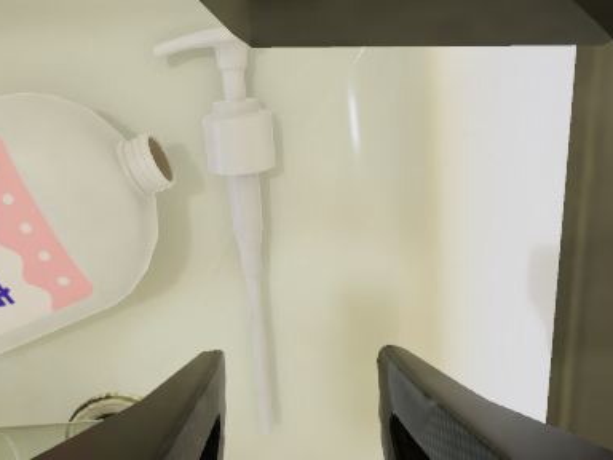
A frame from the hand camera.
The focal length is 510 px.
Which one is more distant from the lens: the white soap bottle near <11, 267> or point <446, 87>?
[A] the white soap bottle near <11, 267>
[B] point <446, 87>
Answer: A
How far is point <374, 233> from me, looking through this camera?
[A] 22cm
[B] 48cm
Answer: A
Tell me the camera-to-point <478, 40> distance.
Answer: 3cm
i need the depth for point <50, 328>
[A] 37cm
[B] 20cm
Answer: B
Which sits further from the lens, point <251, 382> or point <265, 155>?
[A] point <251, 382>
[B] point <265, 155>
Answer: A
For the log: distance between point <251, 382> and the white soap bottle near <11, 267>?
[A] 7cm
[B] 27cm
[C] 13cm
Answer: C
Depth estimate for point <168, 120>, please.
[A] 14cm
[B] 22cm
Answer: B
